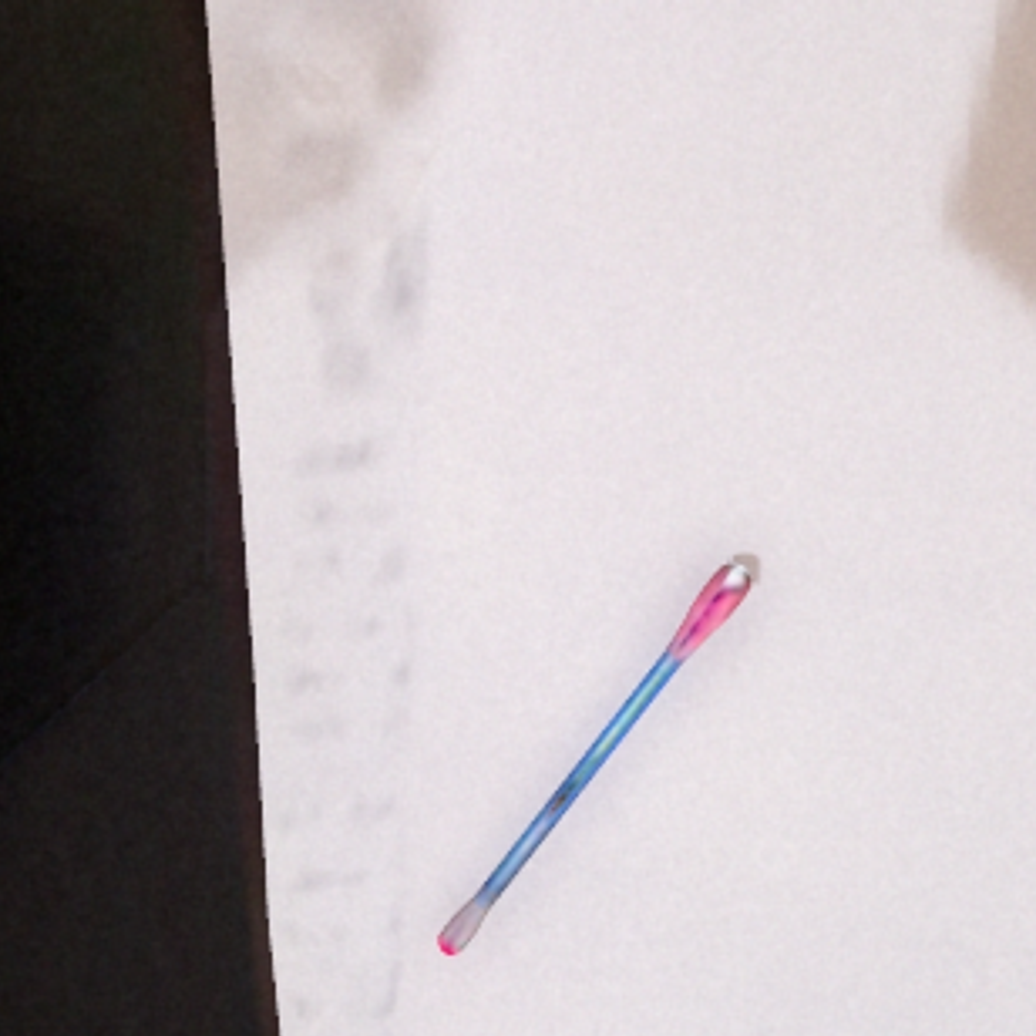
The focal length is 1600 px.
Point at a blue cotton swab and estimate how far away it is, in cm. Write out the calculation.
Location: (734, 593)
Edge pixels: (440, 946), (742, 568)
Size in pixels = sqrt((742 - 440)^2 + (946 - 568)^2) = 484 px
Actual size: about 7.9 cm
Depth = focal length * actual size / size in pixels = 1600 * 7.9 / 484 = 26.1 cm
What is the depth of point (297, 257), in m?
0.244
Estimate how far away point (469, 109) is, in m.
0.239
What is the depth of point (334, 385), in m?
0.248
